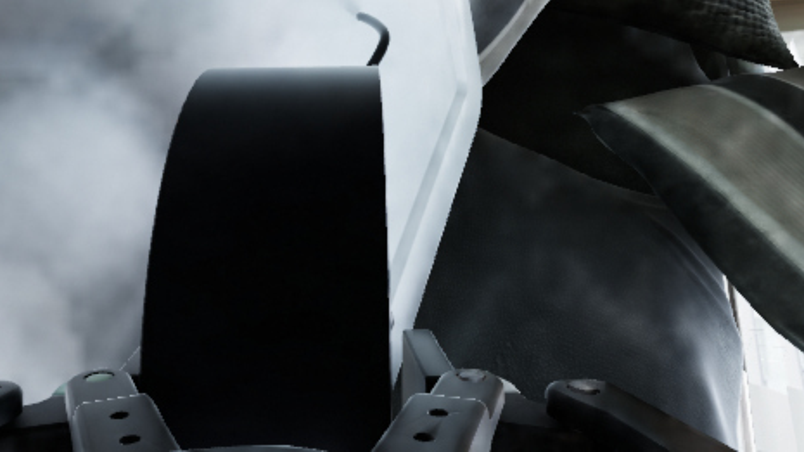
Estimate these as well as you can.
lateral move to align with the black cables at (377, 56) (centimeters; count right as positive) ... 3.6
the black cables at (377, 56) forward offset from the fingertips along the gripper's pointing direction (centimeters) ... 13.6
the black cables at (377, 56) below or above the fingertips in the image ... above
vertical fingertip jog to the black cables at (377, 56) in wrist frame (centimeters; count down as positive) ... -9.5
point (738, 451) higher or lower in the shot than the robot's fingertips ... lower
